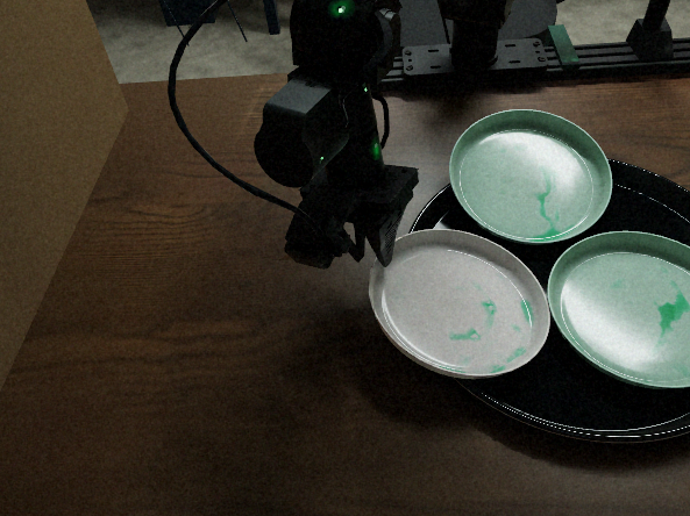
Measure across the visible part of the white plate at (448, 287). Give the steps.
Real size ≈ 18.6 cm
Opposite edges: (373, 262), (542, 346)
Apparent size = √((542 - 373)² + (346 - 262)²) = 189 px
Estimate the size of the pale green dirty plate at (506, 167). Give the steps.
Real size ≈ 18.5 cm
Opposite edges: (449, 177), (612, 177)
Apparent size = 612 - 449 = 163 px
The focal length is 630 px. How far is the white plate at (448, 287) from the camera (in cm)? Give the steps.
Depth = focal length × real size / apparent size = 630 × 18.6 / 189 = 62.0 cm
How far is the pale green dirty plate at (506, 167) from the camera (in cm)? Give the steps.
Depth = focal length × real size / apparent size = 630 × 18.5 / 163 = 71.5 cm
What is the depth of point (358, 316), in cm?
67.8
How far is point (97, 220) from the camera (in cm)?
81.5
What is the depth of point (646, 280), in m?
0.660
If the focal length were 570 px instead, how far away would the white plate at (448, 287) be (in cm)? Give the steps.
Depth = focal length × real size / apparent size = 570 × 18.6 / 189 = 56.1 cm
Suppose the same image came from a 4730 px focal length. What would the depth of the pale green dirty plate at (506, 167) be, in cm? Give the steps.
Depth = focal length × real size / apparent size = 4730 × 18.5 / 163 = 536.8 cm
